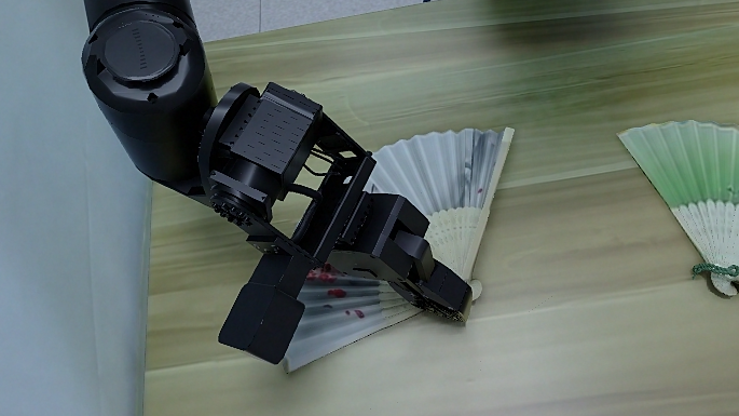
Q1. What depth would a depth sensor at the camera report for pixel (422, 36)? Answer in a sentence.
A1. By my estimate, pixel (422, 36) is 72.3 cm from the camera.

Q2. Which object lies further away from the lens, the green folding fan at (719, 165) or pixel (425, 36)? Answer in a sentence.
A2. Of the green folding fan at (719, 165) and pixel (425, 36), the more remote from the camera is pixel (425, 36).

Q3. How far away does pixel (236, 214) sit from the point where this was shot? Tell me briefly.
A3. The z-distance from the camera to pixel (236, 214) is 37.5 cm.

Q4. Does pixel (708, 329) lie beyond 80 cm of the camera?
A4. No

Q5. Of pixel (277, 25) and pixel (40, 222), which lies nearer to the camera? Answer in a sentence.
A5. In the comparison between pixel (277, 25) and pixel (40, 222), the closer to the camera is pixel (40, 222).

